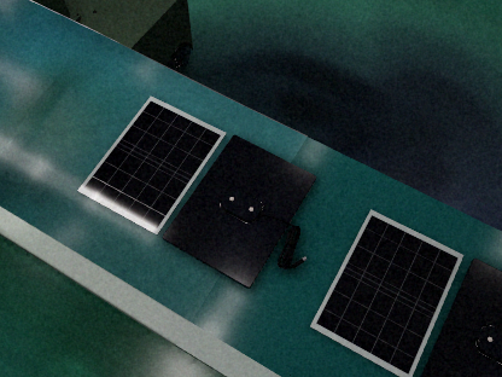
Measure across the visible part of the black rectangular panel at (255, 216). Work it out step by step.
True span ≈ 17.8 cm
Edge pixels: (199, 184), (297, 241)
Span in pixels = sqrt((297 - 199)^2 + (241 - 184)^2) = 113 px
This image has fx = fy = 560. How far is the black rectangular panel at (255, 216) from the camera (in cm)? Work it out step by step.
Distance = focal length * true span / span in pixels = 560 * 17.8 / 113 = 88.2 cm
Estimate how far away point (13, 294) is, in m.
0.82
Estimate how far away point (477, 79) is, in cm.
185.1
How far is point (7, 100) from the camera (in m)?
0.95
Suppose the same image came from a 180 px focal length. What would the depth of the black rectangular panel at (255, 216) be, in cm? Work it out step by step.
Distance = focal length * true span / span in pixels = 180 * 17.8 / 113 = 28.4 cm
